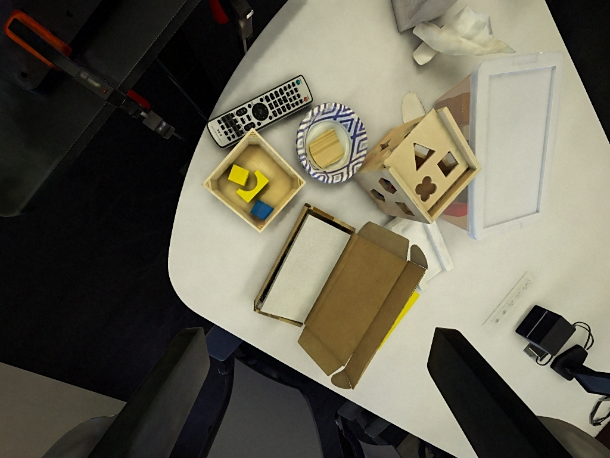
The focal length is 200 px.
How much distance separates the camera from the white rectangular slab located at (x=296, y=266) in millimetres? Approx. 422 millimetres.
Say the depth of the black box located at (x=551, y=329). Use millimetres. Approx. 659 millimetres.
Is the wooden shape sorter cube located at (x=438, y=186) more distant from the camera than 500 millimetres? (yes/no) No.
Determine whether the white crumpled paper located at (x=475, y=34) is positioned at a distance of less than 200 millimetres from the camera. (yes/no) No.
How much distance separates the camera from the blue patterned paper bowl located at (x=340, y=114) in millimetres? Approx. 400 millimetres.
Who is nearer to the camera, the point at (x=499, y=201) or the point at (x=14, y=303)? The point at (x=499, y=201).
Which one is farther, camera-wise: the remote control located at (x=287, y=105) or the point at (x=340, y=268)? The point at (x=340, y=268).
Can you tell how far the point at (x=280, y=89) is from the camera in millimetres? Approx. 371 millimetres.
